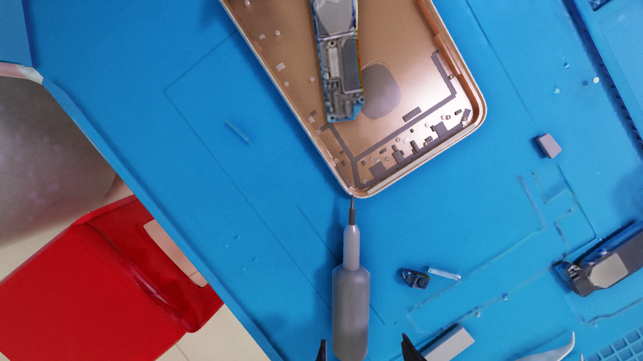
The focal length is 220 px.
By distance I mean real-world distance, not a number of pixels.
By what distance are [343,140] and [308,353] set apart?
4.70 inches

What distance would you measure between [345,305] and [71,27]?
7.02 inches

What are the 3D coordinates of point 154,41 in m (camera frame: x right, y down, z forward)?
(-0.077, -0.064, 0.100)

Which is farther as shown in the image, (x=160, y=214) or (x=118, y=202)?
(x=118, y=202)

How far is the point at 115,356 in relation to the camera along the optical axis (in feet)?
1.018

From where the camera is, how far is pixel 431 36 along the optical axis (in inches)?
3.83

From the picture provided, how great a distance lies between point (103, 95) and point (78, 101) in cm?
1.2

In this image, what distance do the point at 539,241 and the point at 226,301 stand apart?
0.167m

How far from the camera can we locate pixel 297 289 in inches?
4.58

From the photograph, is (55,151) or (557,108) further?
(55,151)

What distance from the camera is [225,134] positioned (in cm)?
10.6

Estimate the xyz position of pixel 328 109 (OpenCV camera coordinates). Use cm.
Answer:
(0.3, -3.2, 9.8)

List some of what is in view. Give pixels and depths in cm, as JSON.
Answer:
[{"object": "grey precision screwdriver", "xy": [344, 312], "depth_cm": 9.7}, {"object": "small pinkish-grey block", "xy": [547, 140], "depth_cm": 10.3}, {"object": "phone logic board", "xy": [344, 47], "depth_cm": 9.4}, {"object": "black speaker module", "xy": [617, 265], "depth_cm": 10.9}]

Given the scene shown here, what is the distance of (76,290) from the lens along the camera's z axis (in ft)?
0.966

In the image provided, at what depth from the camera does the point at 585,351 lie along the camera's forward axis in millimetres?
122

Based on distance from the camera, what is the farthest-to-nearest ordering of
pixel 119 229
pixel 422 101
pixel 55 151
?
1. pixel 55 151
2. pixel 119 229
3. pixel 422 101

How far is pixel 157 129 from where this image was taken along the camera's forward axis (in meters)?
0.105

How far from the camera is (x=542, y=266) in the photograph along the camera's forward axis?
115 millimetres
